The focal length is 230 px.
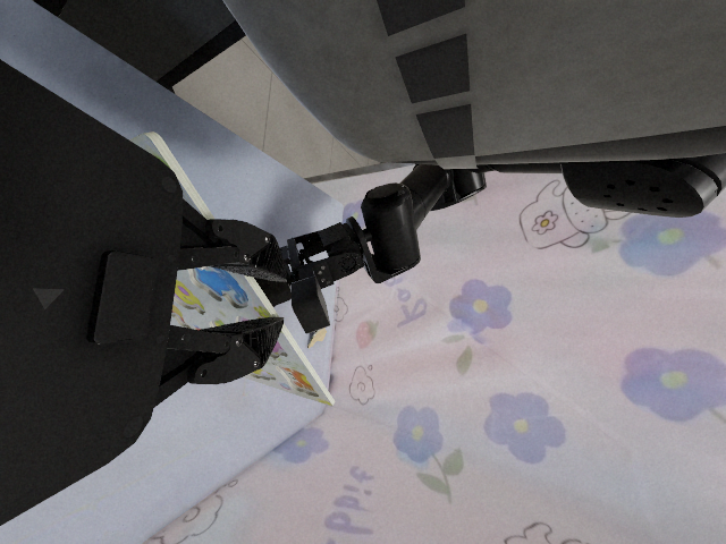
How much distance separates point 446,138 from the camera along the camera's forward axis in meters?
0.123

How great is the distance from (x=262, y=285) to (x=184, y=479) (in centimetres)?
32.8

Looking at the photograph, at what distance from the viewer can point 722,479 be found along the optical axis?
1.014ft

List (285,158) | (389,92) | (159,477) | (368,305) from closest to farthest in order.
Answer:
(389,92) < (159,477) < (368,305) < (285,158)

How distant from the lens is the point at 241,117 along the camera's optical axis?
3.772 ft

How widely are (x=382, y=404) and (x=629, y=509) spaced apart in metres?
0.423

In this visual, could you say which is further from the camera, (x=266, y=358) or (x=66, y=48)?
(x=66, y=48)

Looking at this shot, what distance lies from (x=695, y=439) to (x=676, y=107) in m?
0.519

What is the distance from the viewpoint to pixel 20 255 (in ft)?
0.133

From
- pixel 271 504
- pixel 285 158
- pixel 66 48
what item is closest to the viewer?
pixel 66 48

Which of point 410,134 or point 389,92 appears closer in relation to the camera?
point 389,92

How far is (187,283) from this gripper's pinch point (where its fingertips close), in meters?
0.096

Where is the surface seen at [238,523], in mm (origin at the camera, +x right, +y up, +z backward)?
(-181, -367, -332)

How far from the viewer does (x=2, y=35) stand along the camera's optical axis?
7.88 inches

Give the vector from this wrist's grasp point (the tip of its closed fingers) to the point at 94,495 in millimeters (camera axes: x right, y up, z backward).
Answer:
(-238, -235, -65)

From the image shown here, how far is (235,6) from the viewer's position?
3.40 inches

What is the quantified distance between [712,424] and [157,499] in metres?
0.775

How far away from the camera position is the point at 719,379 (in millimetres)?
315

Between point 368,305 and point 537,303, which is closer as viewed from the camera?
point 537,303

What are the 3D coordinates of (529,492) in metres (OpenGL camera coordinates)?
(0.286, -0.379, -0.391)

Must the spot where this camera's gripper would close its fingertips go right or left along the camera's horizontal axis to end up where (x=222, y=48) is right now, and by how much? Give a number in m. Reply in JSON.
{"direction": "left", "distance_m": 0.132}

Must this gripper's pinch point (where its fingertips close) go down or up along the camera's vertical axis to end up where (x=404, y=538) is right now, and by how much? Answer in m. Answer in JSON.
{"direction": "down", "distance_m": 0.347}

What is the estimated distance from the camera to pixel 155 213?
6.4cm

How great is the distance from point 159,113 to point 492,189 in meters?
0.579

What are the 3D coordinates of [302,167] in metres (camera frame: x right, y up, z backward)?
(-0.412, 0.712, -1.540)

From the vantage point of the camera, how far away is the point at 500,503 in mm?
379

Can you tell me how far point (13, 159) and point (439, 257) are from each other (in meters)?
0.554
